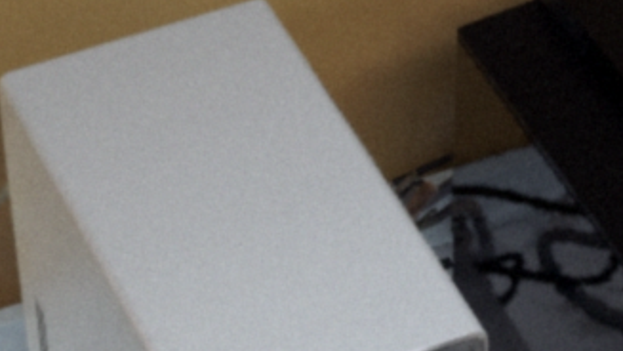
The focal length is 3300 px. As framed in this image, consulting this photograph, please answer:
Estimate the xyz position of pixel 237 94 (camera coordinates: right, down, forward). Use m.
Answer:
(-0.045, -0.049, 1.977)

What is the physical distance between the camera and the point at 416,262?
73.40 inches

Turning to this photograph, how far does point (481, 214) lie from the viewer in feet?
7.189

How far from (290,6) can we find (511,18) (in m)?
0.197

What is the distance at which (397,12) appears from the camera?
2.310m

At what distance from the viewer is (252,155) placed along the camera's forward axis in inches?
76.22

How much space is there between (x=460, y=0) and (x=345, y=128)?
397 millimetres

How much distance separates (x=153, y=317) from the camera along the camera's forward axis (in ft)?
6.031

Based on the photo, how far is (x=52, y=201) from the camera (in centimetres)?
195.4

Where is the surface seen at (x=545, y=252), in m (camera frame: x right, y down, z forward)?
(0.149, 0.049, 2.095)

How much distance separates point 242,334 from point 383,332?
0.256ft

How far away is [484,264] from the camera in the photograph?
87.13 inches

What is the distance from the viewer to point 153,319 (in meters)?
1.837

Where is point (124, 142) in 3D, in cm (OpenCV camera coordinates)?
(-11.0, -2.0, 194.9)

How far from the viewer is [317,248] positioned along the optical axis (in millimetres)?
1875

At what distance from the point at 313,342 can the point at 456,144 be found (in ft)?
1.330

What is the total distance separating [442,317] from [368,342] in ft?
0.149

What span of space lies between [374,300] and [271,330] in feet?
0.202
